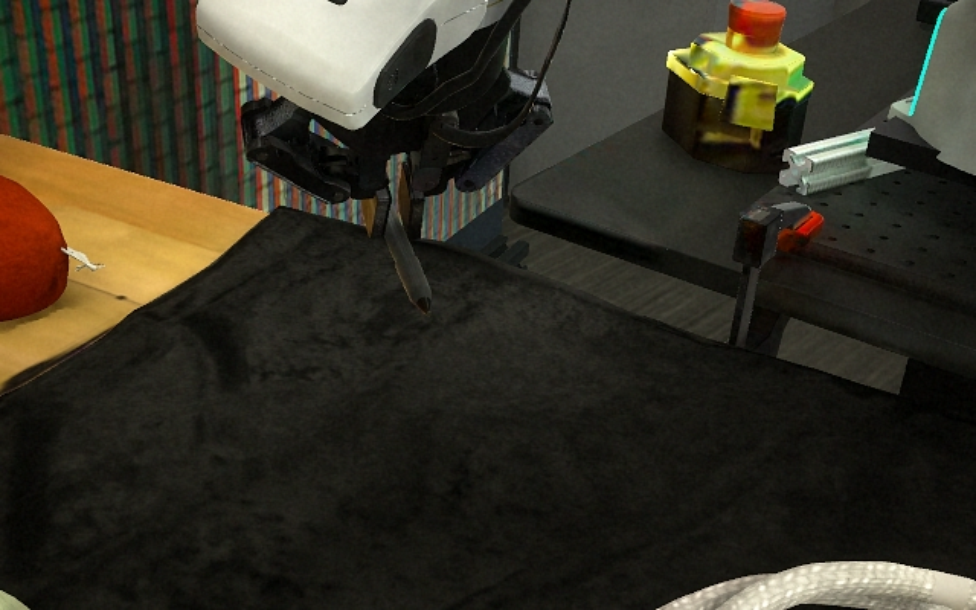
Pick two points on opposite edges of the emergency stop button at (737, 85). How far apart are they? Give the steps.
True span ~ 11.3 cm
Endpoints: (668, 80), (812, 91)
Span in pixels = sqrt((812 - 668)**2 + (91 - 80)**2) = 144 px
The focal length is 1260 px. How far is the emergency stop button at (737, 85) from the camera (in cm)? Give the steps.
Distance from the camera = focal length * true span / span in pixels = 1260 * 11.3 / 144 = 98.9 cm
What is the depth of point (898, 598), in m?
0.517
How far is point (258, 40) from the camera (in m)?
0.387
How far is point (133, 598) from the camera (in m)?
0.506
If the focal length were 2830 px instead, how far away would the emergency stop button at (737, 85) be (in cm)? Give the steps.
Distance from the camera = focal length * true span / span in pixels = 2830 * 11.3 / 144 = 222.1 cm
